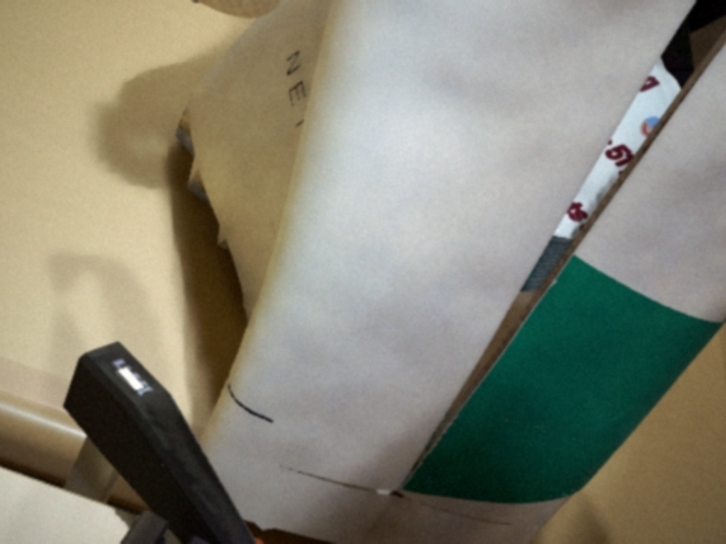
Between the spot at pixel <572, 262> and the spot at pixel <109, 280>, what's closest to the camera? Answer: The spot at pixel <572, 262>.
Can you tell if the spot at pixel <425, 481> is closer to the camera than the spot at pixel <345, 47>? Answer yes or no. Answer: No.
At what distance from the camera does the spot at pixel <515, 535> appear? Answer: 24.9 inches.
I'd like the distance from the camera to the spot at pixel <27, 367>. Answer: 25.2 inches.
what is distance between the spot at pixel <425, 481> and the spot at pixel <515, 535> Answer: 2.1 inches.
